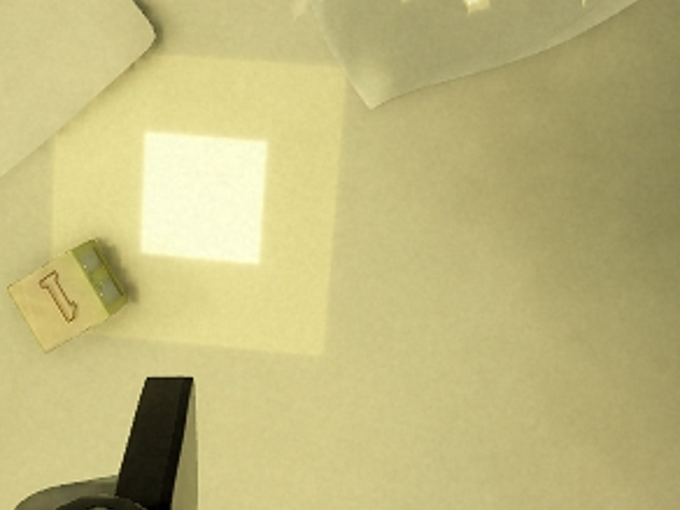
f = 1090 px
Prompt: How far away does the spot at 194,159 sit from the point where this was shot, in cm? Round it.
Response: 42 cm

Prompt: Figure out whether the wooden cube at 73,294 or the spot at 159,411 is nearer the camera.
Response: The spot at 159,411

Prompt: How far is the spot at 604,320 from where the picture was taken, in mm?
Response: 427 mm

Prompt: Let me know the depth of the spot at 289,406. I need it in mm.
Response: 437 mm

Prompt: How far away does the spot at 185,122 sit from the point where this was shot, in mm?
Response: 423 mm

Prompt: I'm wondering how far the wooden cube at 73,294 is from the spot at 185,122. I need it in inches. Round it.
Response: 3 in

